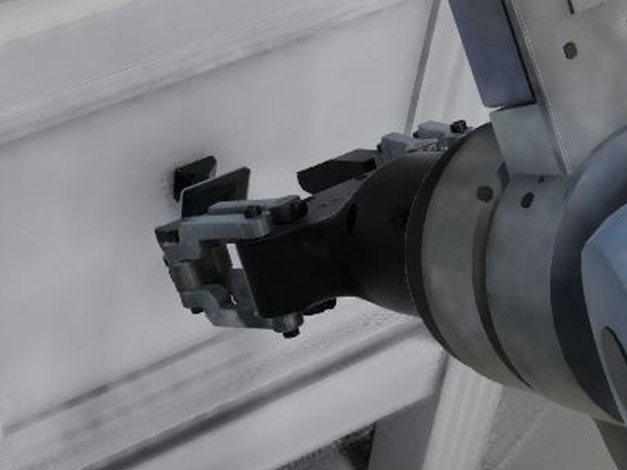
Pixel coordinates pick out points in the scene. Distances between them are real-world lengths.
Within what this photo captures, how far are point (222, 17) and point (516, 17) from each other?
0.685 feet

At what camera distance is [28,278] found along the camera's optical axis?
1.905 feet

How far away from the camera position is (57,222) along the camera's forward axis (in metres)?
0.565

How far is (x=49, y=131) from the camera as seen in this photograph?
0.527 m

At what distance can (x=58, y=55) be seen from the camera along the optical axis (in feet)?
1.611

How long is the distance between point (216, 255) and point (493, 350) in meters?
0.153

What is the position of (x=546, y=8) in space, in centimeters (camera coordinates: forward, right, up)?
(33.3, 5.1, 5.0)

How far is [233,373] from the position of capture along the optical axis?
2.327ft

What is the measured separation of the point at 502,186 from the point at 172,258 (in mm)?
155

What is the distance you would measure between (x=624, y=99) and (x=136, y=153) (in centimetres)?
25.9

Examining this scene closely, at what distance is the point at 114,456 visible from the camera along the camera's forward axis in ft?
2.348

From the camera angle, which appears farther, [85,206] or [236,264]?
[236,264]

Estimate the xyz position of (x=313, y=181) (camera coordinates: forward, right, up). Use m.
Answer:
(0.571, 0.000, 0.020)

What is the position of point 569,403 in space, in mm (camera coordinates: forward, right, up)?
(355, 61, -40)

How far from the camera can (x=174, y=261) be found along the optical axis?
1.588ft

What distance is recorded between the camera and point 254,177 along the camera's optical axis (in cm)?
61.6

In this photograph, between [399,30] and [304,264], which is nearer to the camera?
[304,264]

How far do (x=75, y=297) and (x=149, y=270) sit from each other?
0.034 meters

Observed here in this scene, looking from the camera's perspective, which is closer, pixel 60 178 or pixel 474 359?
pixel 474 359

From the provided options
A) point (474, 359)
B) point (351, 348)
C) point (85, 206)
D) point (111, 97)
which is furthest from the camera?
point (351, 348)

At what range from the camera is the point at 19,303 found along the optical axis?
589 mm

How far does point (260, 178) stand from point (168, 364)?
0.110 meters

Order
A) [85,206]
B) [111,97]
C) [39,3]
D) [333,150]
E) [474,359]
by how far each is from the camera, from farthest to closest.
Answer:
[333,150]
[85,206]
[111,97]
[39,3]
[474,359]
